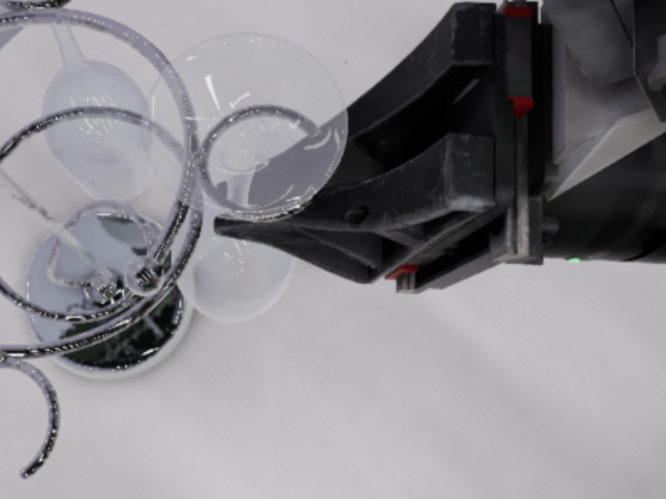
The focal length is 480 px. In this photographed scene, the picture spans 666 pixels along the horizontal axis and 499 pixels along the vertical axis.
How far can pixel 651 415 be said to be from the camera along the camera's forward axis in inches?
18.24

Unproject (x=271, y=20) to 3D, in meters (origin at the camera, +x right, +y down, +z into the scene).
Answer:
(-0.072, -0.210, 0.497)

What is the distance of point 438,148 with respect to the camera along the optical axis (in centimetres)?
16.1

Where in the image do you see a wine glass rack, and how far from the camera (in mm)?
(123, 301), 244 mm

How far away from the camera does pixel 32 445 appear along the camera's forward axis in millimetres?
329

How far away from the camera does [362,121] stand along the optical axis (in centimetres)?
19.7

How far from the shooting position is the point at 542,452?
0.433 meters

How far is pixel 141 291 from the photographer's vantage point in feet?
0.490

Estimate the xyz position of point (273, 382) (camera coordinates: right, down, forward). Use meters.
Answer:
(-0.056, 0.116, 0.396)

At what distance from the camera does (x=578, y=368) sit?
1.514 feet

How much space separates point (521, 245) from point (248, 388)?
287mm

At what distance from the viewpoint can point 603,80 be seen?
0.466 feet
